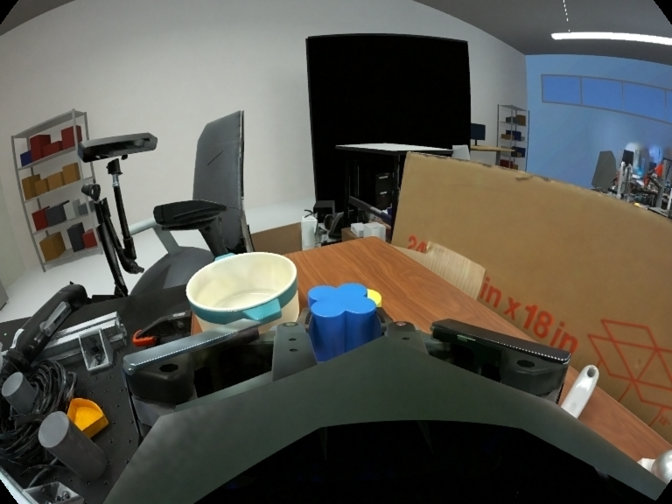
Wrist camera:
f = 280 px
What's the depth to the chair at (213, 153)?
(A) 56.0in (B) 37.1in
B
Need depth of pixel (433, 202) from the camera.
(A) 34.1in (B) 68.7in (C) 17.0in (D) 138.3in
C
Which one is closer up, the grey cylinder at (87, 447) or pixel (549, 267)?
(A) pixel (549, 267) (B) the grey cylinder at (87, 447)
B
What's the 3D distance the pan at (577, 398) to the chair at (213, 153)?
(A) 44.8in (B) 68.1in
A
